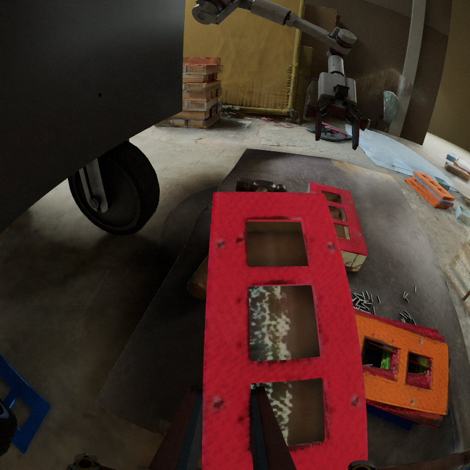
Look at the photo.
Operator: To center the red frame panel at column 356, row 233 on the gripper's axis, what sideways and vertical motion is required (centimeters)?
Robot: To line the gripper up with the red frame panel at column 356, row 233 in its own frame, it should move 18.1 cm to the right and 10.5 cm up.
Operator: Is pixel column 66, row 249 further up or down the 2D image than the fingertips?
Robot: Pixel column 66, row 249 is further up in the 2D image.
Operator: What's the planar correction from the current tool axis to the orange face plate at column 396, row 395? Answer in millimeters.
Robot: Go 143 mm to the right and 49 mm down.
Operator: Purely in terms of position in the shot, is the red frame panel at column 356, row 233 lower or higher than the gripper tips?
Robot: The red frame panel at column 356, row 233 is higher in the shot.
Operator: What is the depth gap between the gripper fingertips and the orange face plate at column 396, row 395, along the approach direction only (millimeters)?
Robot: Close to 46 mm.
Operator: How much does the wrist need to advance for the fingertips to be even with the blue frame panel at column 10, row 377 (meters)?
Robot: The blue frame panel at column 10, row 377 is 0.086 m ahead.
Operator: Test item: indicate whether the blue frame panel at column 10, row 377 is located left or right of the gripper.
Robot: That's left.
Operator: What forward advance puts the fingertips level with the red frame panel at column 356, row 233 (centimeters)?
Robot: 21.6 cm ahead.
